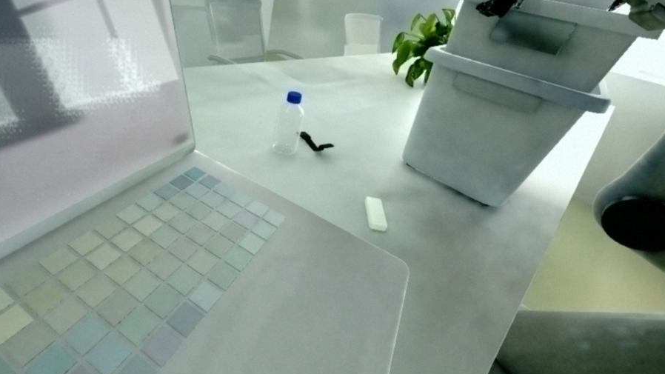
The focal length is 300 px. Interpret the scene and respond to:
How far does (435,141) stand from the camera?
71.6 centimetres

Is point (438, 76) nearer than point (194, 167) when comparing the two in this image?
No

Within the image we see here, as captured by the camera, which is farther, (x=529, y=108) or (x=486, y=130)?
(x=486, y=130)

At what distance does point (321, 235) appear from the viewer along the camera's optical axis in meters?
0.27

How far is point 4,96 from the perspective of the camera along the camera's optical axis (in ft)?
0.45

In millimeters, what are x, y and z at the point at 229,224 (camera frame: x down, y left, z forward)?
(30, 88, 241)

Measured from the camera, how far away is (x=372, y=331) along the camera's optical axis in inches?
8.57

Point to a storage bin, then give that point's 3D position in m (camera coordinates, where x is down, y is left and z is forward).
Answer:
(486, 141), at (-0.096, -0.292, 0.659)

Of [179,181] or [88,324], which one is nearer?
[88,324]

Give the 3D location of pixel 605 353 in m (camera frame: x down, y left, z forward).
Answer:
(0.352, -0.569, 0.815)

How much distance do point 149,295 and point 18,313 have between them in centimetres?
6.6

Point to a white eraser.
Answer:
[380,221]

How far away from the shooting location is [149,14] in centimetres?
20.8

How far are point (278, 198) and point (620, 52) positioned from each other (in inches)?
22.76

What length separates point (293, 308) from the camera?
0.21m

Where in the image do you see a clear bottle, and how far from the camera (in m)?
(291,113), 0.626 m

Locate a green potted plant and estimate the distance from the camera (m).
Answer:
[438,32], 1.325 m

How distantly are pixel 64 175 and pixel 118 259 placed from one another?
0.227 feet

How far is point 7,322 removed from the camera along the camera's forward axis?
0.14 metres

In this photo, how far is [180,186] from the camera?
0.832ft

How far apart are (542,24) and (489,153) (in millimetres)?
237
